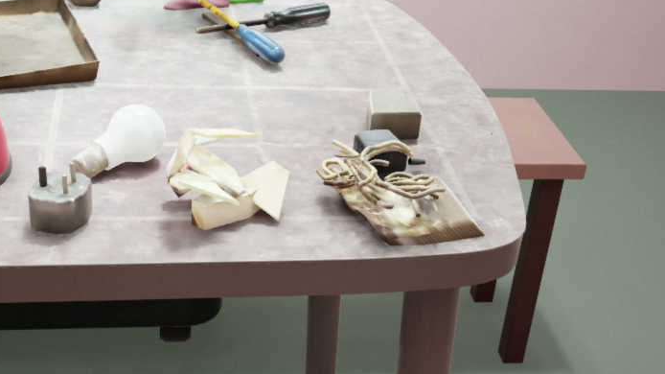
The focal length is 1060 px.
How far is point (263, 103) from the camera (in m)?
1.20
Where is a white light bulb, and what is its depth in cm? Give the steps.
Location: (121, 142)
Edge pixels: (93, 176), (156, 113)
Size in the image = sqrt((156 - 93)^2 + (176 - 113)^2) = 89 px
Actual size ≈ 8.7 cm
Distance = focal length * actual size / size in the image = 1060 * 8.7 / 89 = 103.6 cm
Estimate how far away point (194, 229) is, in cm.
95.1
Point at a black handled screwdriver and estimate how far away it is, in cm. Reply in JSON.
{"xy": [270, 21], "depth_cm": 139.5}
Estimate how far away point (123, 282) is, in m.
0.91
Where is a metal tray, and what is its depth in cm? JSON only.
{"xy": [18, 50], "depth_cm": 128.0}
